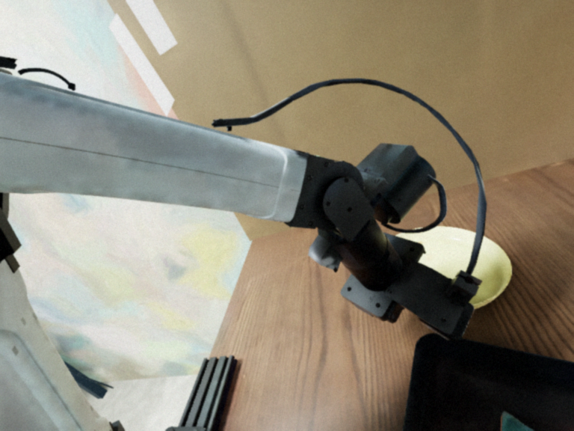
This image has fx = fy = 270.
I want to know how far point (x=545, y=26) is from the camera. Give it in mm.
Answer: 434 mm
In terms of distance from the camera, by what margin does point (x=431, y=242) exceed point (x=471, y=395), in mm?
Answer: 182 mm
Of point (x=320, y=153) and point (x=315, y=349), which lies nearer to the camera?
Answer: Point (x=315, y=349)
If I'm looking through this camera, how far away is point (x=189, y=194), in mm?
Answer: 168 mm
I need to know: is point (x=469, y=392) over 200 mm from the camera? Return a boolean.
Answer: True
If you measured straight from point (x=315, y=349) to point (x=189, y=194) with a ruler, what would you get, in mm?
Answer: 350 mm
